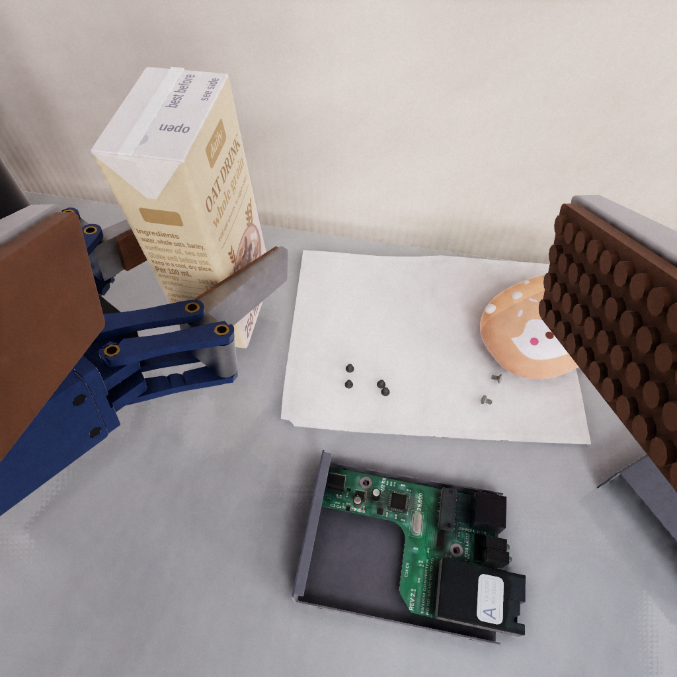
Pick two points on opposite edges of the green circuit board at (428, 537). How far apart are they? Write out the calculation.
True size ~ 6.0 cm
Edges: (414, 613), (438, 488)
Apparent size = sqrt((438 - 414)**2 + (613 - 488)**2) = 127 px
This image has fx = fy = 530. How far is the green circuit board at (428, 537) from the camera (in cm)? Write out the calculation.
Depth = focal length * true size / apparent size = 530 * 6.0 / 127 = 25.0 cm
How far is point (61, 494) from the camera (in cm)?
28.1
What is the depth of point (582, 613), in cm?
25.2
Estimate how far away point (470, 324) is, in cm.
33.8
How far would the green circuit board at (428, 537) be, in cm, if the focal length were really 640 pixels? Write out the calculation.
Depth = focal length * true size / apparent size = 640 * 6.0 / 127 = 30.2 cm
